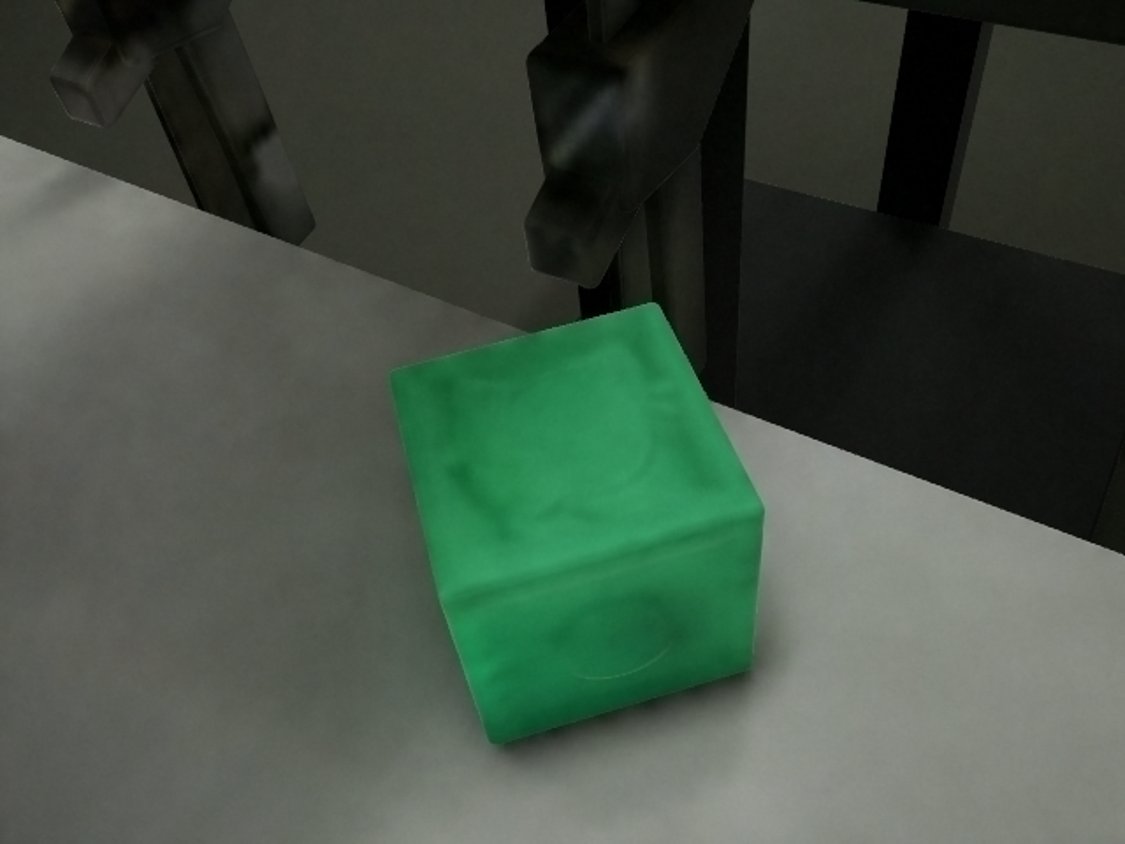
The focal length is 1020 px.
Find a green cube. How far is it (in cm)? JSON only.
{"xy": [521, 496], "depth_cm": 16.9}
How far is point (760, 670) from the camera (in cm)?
20.2
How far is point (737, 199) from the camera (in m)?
0.54
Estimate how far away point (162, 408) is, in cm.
26.9
